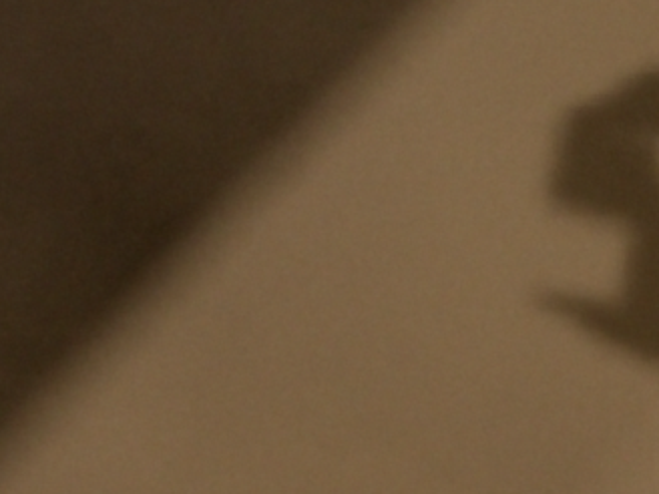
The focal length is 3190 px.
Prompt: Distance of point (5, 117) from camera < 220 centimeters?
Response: yep

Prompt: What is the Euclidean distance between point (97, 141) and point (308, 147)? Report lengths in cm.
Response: 11 centimeters

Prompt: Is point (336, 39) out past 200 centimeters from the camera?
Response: nope

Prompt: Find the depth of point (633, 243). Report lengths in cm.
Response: 161 centimeters

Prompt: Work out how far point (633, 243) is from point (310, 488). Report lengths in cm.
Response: 21 centimeters

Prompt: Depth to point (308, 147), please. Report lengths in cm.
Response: 161 centimeters

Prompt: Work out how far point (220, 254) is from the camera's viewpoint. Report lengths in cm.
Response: 158 centimeters

